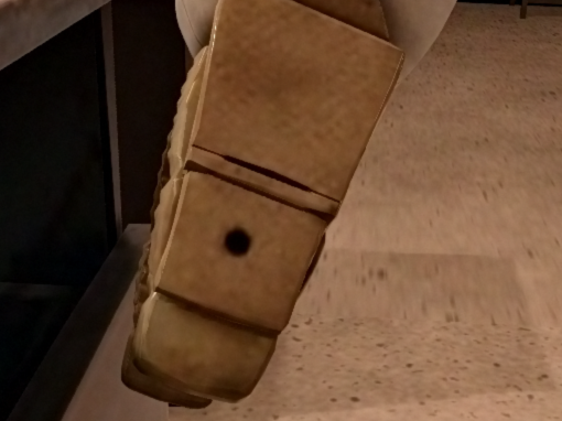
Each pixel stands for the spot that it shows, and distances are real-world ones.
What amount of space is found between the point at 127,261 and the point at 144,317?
0.783ft

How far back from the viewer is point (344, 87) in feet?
0.688

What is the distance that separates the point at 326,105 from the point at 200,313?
0.181 feet

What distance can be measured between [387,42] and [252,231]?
0.060m

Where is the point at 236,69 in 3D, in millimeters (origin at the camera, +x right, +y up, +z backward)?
(-10, 31, -204)

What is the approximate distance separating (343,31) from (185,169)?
51mm

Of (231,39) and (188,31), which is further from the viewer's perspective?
(188,31)

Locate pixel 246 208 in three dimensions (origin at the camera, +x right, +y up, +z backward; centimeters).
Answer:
(-0.7, 0.0, -19.6)

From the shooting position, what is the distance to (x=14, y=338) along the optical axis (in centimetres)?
43.7

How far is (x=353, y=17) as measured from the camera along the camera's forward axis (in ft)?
0.718

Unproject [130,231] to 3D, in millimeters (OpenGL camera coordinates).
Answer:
(-74, -11, -456)

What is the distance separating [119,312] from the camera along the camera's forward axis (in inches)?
15.30

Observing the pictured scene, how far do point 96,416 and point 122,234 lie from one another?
4.60 inches

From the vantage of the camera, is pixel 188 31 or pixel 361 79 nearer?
pixel 361 79

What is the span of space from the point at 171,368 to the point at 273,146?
0.172ft

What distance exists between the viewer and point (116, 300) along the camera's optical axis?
391 mm

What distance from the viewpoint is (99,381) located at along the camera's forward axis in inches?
14.26

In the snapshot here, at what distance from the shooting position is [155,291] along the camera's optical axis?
0.191 m

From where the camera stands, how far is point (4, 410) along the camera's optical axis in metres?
0.347

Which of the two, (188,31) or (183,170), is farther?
(188,31)

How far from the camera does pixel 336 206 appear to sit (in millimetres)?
201
